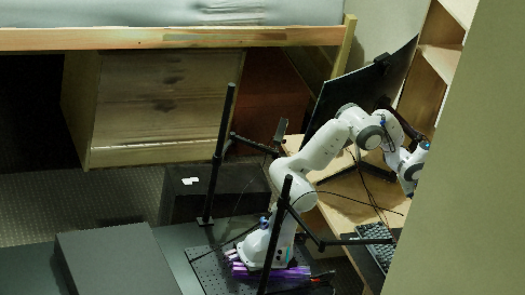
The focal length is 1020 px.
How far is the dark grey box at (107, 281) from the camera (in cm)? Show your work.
True size ≈ 36.9 cm
Edge pixels: (68, 289), (171, 270)
Size in pixels = sqrt((171 - 68)^2 + (289 - 270)^2) = 105 px
Distance = focal length * true size / size in pixels = 1020 * 36.9 / 105 = 358.5 cm
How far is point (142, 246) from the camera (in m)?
3.796
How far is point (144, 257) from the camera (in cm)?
375.1
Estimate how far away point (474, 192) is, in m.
2.647
